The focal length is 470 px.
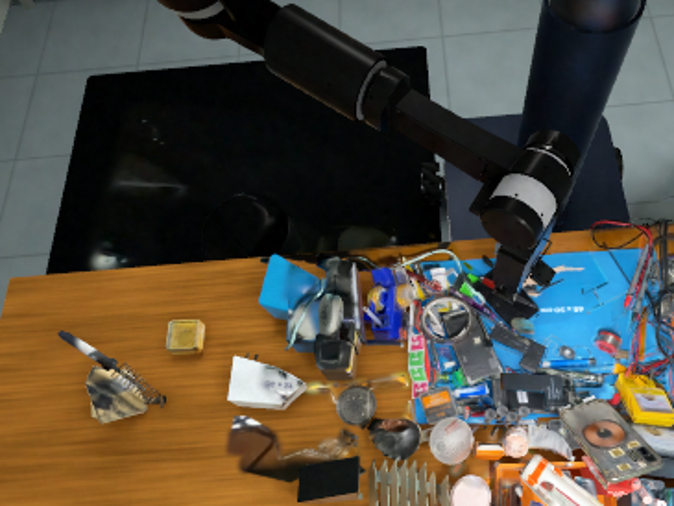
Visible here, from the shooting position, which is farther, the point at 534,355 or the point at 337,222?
the point at 337,222

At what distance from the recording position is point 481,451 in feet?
1.947

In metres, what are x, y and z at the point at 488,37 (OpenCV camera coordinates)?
(0.595, -0.820, 1.851)

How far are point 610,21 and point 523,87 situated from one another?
1.103m

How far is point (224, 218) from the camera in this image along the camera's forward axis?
1.368m

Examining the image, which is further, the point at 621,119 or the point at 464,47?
the point at 464,47

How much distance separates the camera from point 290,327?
0.784 metres

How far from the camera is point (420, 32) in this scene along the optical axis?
76.22 inches

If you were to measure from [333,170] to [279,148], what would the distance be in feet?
0.734

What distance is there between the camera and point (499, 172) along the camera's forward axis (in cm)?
43.5

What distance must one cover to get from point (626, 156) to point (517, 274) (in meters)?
1.238

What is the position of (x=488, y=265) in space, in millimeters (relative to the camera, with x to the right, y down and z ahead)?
(276, 21, 818)

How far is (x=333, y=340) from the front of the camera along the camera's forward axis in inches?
28.84

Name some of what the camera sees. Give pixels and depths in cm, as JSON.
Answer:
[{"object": "clear plastic cup", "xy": [445, 447], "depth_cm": 63.4}, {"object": "black box", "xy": [329, 479], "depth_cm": 64.0}]

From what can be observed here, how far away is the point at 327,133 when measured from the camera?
5.929 feet

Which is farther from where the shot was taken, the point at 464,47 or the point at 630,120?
the point at 464,47

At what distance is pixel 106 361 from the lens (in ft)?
2.575

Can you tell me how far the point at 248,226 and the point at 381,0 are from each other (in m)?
1.202
